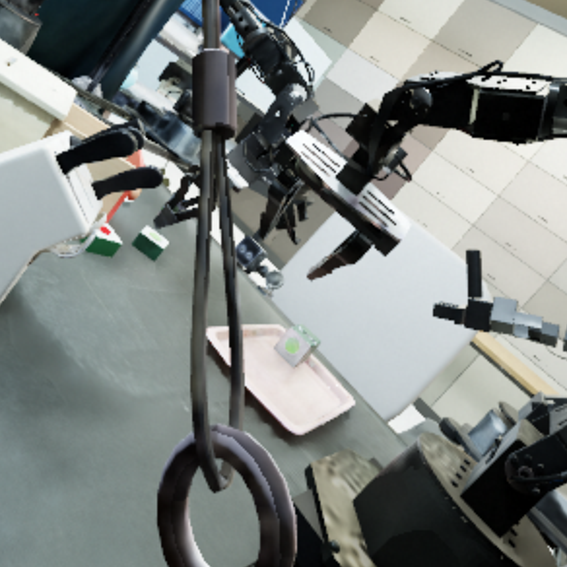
depth of the pink tray at <313, 387>
(in metres) Number only. 0.711
Which of these two is further from the camera: the spot at <49, 274>, the spot at <92, 447>? spot at <49, 274>
is the spot at <301, 210> closer than 0.8 m to the camera No
Depth of the spot at <55, 546> from the viewer, in metres? Number only. 0.297
What's the range from the camera to the spot at <63, 90>, in metres? Number only. 0.607
How far back from the lens is the spot at <26, 371>, in metres? Number only. 0.378
